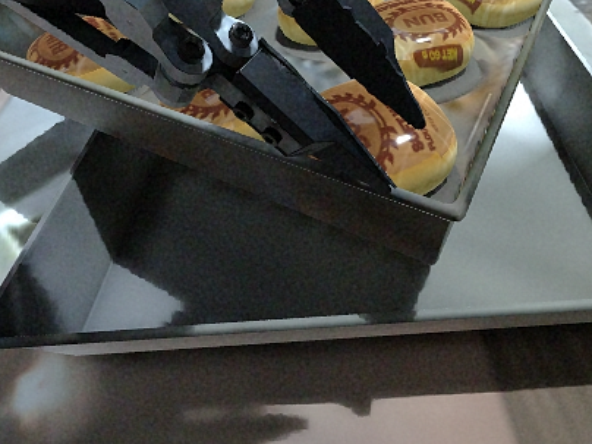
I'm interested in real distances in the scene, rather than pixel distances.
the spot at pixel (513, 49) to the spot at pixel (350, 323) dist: 25.9 cm
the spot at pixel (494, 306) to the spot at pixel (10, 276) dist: 26.9 cm
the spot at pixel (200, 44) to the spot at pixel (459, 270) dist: 21.9 cm
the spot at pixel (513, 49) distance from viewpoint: 24.9 cm
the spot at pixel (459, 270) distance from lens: 23.2 cm
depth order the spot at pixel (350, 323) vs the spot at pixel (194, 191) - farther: the spot at pixel (194, 191)
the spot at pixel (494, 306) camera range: 15.9 cm
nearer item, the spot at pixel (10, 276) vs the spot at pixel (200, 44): the spot at pixel (200, 44)
